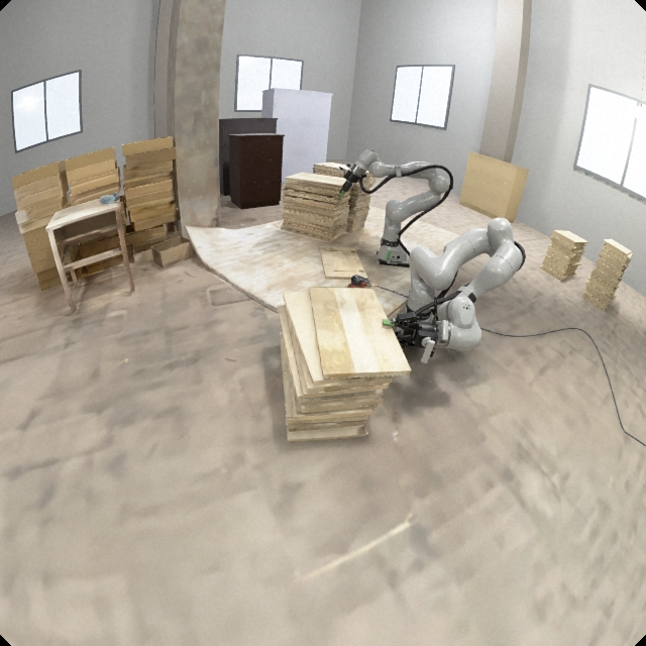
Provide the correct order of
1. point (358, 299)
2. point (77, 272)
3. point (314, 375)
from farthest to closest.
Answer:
1. point (77, 272)
2. point (358, 299)
3. point (314, 375)

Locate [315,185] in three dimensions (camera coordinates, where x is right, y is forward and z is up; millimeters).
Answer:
(-53, 2004, 957)

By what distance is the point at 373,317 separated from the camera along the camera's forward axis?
1017 millimetres

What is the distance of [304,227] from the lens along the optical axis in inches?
87.90

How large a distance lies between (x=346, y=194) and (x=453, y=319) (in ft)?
4.851

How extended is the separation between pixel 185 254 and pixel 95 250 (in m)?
0.642

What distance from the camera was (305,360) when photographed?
0.860 m

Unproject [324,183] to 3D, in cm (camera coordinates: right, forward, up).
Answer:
(1.0, 196.1, 95.2)

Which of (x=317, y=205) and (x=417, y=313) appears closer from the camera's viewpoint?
(x=417, y=313)

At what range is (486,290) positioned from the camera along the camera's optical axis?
1046 mm

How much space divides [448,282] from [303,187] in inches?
54.71

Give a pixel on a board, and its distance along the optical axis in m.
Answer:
(359, 309), 1.050 m

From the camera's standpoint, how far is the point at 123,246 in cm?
134.4

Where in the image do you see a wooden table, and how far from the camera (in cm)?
(96, 213), 115.2 cm

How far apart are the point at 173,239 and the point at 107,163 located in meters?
0.700

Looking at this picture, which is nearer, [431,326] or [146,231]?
[431,326]

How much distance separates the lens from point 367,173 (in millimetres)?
2119

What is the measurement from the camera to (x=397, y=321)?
37.78 inches

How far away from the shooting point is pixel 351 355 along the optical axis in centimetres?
85.5
